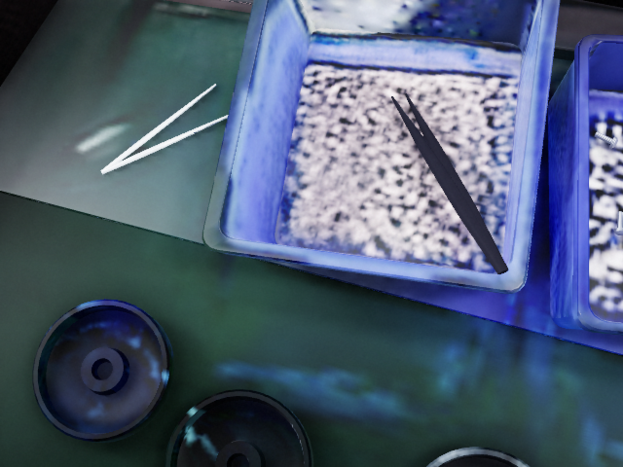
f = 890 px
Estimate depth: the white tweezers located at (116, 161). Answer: 44.9 cm
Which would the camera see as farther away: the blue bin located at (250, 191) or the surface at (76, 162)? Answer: the surface at (76, 162)
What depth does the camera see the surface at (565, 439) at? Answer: 38.5 cm
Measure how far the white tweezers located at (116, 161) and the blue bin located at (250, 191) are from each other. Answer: 9.4 cm
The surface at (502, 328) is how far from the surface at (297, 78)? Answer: 15.3 cm
